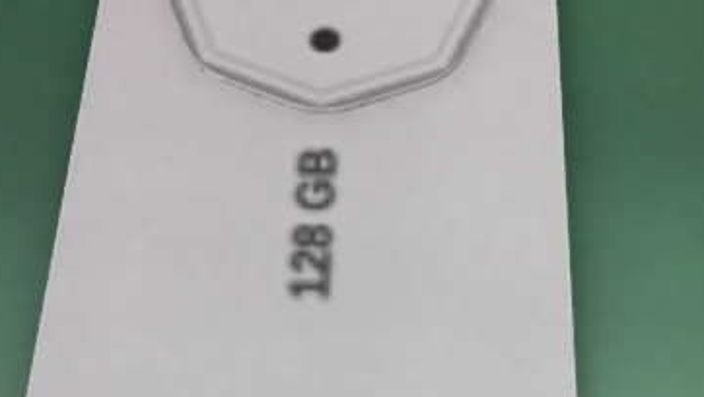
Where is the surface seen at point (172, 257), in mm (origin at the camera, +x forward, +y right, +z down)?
(183, -26, 9)

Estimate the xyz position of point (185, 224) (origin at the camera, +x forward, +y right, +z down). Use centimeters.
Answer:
(18.5, -2.5, 0.4)

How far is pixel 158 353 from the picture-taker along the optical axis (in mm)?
175

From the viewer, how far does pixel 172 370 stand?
174mm

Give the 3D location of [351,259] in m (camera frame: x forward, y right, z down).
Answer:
(0.182, 0.000, 0.009)

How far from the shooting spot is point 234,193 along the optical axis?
18.8 centimetres

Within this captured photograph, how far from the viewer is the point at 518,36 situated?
0.203 metres

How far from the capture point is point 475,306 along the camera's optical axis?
7.00 inches

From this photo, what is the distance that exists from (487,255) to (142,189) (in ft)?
0.173

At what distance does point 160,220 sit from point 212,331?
2.0 cm

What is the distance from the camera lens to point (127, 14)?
0.206 meters

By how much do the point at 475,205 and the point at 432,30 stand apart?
0.108 feet

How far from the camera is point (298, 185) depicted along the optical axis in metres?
0.189

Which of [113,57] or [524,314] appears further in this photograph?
[113,57]

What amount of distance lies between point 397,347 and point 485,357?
0.012 meters

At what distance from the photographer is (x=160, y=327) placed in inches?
6.96

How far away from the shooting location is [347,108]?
19.5cm

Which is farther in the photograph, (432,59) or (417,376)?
(432,59)

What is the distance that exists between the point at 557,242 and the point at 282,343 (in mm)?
43

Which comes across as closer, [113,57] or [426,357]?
[426,357]

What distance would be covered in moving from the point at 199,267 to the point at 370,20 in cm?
5.1
